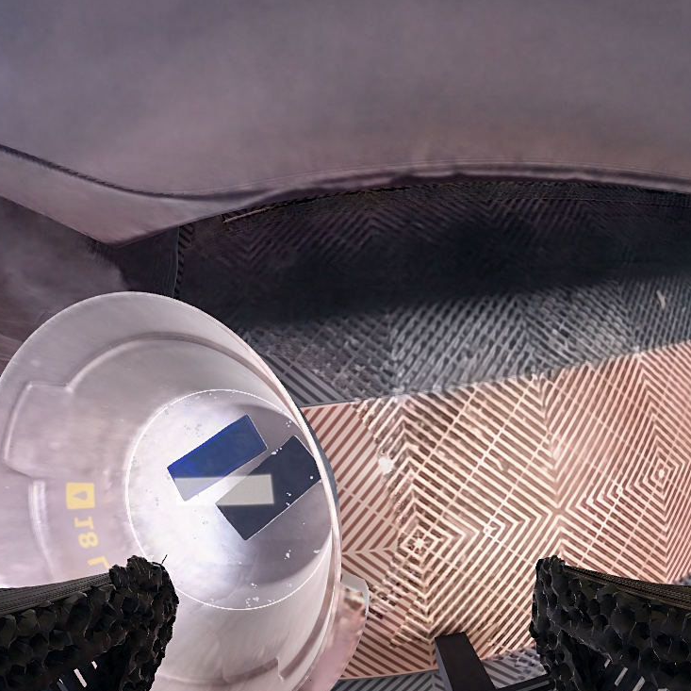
pixel (645, 156)–pixel (6, 573) distance (m) ... 0.655
pixel (645, 156) range from camera (m) ... 0.219
pixel (6, 573) observed depth (m) ... 0.179
